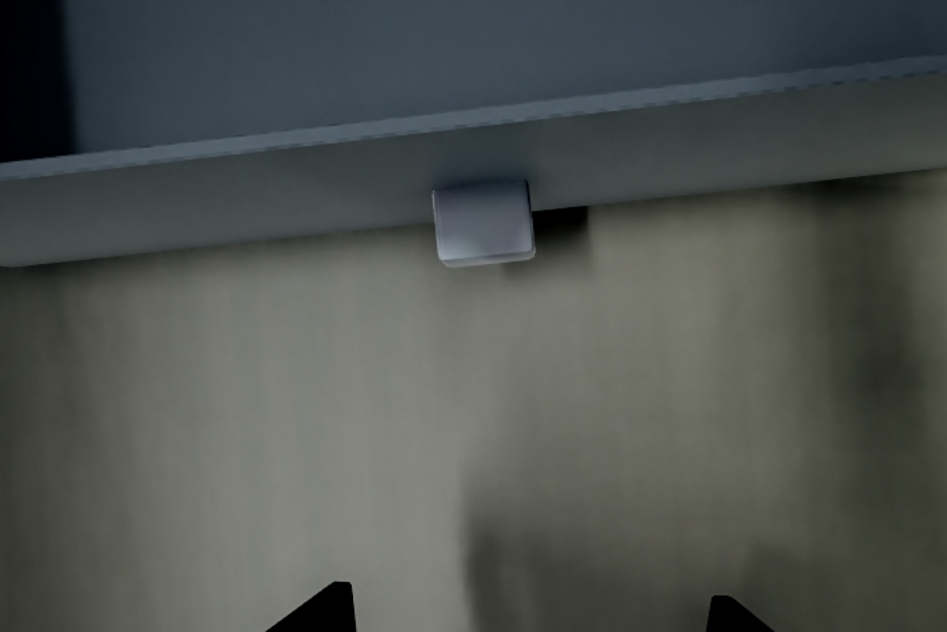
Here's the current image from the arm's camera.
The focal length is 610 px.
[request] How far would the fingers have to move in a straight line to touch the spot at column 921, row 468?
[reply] around 97 millimeters
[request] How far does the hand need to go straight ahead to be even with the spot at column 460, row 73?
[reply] around 72 millimeters
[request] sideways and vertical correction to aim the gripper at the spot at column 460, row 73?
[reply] left: 17 millimeters, up: 88 millimeters
